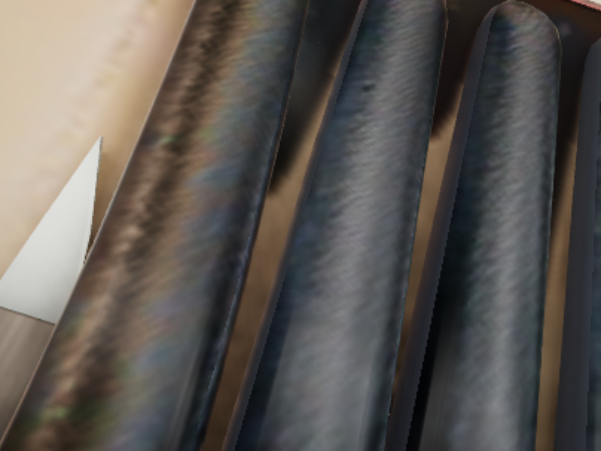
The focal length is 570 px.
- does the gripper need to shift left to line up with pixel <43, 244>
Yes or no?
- yes
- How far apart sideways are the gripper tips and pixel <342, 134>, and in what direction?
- 0.9 cm left
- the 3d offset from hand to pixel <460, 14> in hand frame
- 2.1 cm right, 4.9 cm up, 7.0 cm forward
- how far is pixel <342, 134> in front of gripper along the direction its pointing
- 2.5 cm
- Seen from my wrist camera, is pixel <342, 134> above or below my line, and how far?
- 2.4 cm up
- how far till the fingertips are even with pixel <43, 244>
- 0.6 cm
